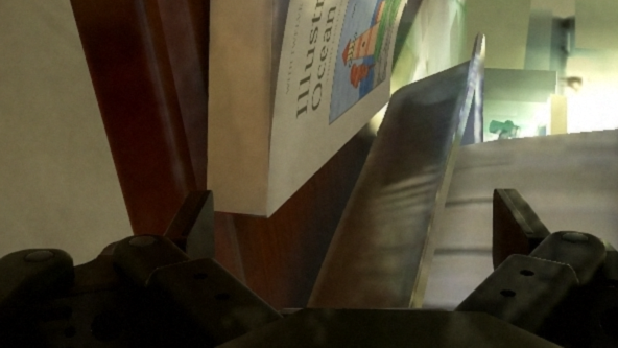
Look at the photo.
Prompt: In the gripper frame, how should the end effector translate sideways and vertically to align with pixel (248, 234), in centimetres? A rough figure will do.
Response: 4 centimetres to the left; 4 centimetres down

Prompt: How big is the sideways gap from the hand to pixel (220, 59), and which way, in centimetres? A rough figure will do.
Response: 4 centimetres to the left

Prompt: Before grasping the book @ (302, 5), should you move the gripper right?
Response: nope

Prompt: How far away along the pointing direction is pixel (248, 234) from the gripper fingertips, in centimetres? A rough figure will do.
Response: approx. 8 centimetres

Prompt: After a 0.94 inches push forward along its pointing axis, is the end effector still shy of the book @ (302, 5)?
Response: yep

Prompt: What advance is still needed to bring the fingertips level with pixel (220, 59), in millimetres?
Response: approx. 50 millimetres

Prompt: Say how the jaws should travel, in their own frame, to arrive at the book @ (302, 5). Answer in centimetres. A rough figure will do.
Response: 2 centimetres to the left; 5 centimetres up; 5 centimetres forward

